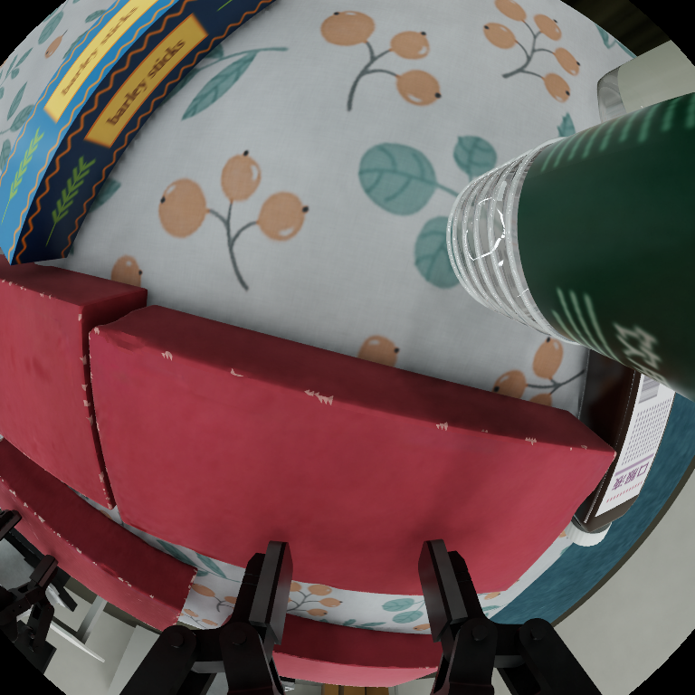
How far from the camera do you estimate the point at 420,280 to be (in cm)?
13.0

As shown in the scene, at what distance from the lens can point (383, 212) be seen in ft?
0.40

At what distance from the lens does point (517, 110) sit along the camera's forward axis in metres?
0.10

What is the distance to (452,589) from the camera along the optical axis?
0.07 meters

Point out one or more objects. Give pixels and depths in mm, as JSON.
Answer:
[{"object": "blue snack box", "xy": [56, 180], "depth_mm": 80}]

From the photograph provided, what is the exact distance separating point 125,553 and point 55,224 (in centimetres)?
24.4

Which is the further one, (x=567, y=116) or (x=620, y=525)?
(x=620, y=525)

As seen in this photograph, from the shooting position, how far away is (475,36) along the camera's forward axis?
90mm

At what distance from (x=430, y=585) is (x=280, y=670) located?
0.30 m

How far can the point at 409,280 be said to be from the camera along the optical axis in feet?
0.43

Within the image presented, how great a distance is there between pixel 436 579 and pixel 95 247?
218mm

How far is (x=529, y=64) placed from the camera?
9.3 cm

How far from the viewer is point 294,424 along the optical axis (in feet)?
0.31

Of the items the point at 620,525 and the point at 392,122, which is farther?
the point at 620,525

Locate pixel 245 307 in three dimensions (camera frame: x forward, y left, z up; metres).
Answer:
(0.135, 0.047, 0.018)

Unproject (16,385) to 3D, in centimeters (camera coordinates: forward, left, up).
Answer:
(9.5, 17.8, -2.1)
